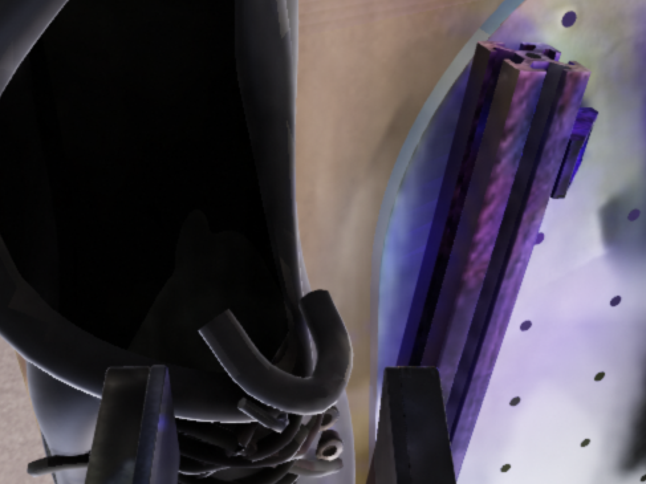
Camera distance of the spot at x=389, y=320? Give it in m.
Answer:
0.31
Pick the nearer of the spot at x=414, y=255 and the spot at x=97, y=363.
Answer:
spot at x=97, y=363
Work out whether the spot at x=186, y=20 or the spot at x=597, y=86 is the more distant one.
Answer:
spot at x=597, y=86
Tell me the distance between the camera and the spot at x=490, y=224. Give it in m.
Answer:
0.27
